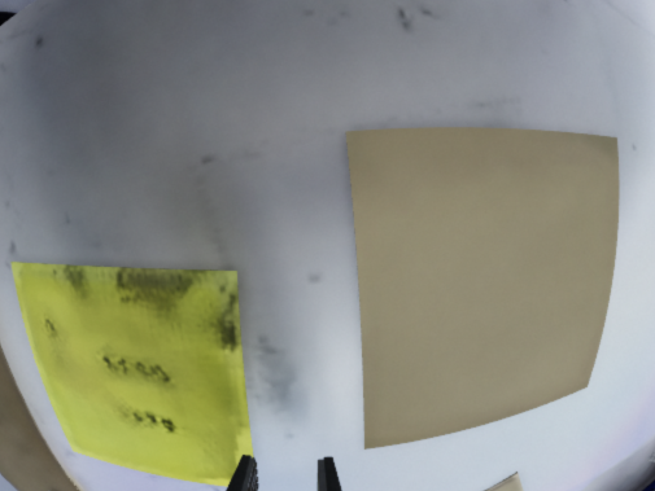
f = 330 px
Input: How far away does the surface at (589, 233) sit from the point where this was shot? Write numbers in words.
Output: one hundred sixty-seven millimetres
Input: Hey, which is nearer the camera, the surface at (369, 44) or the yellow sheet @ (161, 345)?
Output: the surface at (369, 44)
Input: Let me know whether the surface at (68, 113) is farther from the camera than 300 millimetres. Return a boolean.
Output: false
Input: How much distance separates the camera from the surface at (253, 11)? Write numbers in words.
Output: one hundred thirty-four millimetres
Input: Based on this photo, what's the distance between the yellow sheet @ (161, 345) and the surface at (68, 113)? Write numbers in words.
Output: one hundred forty-seven millimetres
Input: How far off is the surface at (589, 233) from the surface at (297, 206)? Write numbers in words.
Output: one hundred eighty-six millimetres
